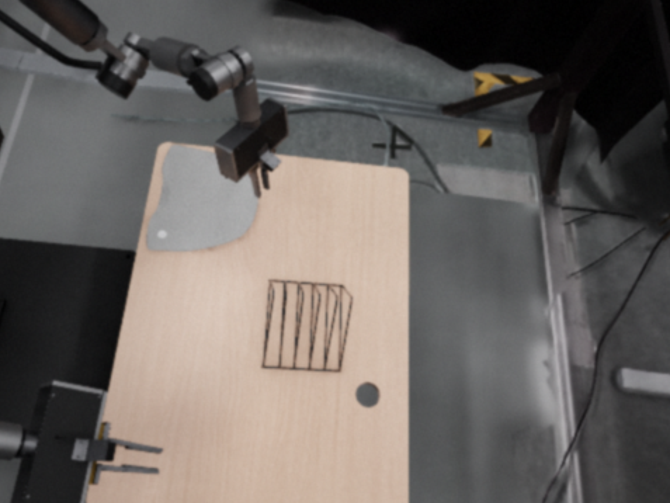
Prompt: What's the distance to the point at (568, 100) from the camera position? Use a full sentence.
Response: From the lens, the point at (568, 100) is about 2.17 m away.

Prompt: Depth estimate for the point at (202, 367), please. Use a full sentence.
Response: The point at (202, 367) appears at a camera distance of 1.24 m.

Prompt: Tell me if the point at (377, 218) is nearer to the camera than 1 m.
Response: no

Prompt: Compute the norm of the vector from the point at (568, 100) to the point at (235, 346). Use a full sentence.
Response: The distance of the point at (568, 100) from the point at (235, 346) is about 1.54 m.

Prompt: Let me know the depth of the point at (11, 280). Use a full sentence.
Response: The estimated depth of the point at (11, 280) from the camera is 1.59 m.

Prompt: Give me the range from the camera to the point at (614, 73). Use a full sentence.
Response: The camera is separated from the point at (614, 73) by 2.22 m.

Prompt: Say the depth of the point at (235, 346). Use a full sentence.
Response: The distance between the camera and the point at (235, 346) comes out to 1.27 m.

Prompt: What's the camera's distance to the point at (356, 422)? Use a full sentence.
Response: The distance between the lens and the point at (356, 422) is 1.24 m.

